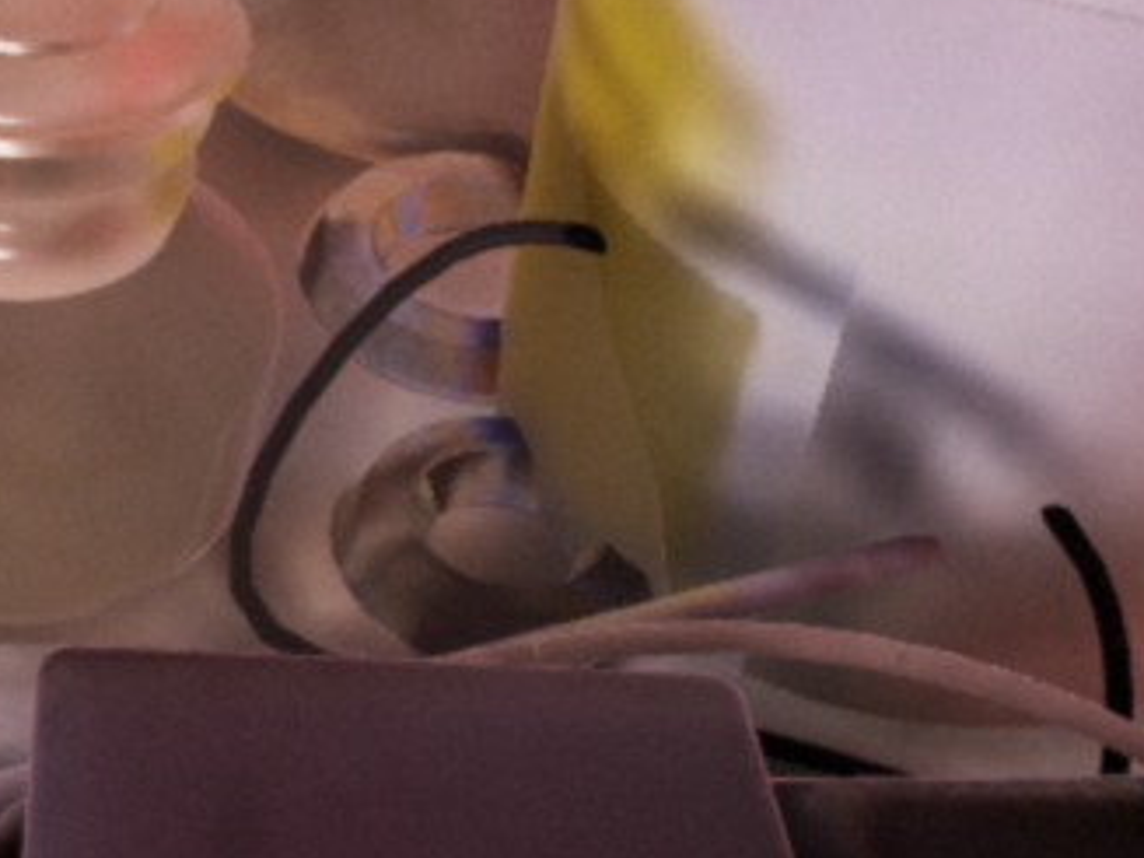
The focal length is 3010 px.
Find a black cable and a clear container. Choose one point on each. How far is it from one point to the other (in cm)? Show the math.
Black cable: pixel (1114, 698), depth: about 34.6 cm
Clear container: pixel (75, 386), depth: about 34.9 cm
Offset in the image plane: about 12.5 cm
Depth offset = 34.9 - 34.6 = 0.3 cm
Distance = sqrt(offset in the image plane^2 + depth offset^2) = sqrt(12.5^2 + 0.3^2) = 12.5 cm
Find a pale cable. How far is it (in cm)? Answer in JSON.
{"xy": [841, 649], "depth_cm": 32.2}
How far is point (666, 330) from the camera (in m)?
0.357
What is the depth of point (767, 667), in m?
0.374
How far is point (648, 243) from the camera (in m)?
0.354
